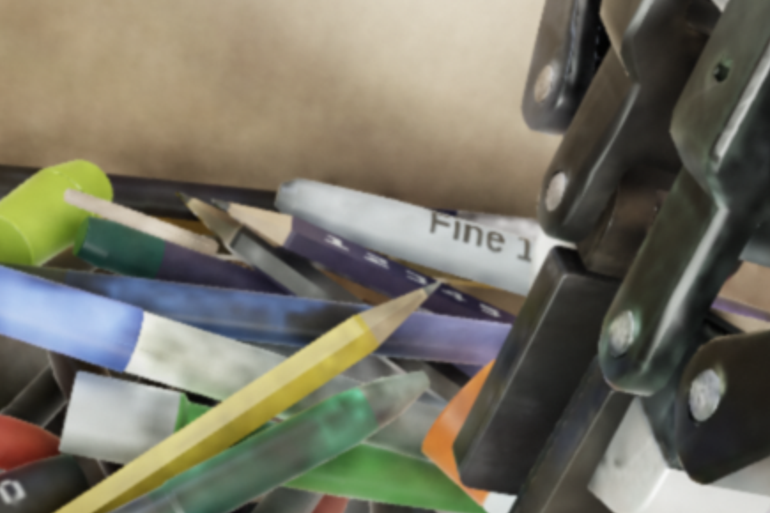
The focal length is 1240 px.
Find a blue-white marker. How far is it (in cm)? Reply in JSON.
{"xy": [110, 344], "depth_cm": 20.6}
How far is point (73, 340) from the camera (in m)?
0.204
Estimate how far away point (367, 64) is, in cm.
24.5
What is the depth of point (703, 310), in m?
0.126
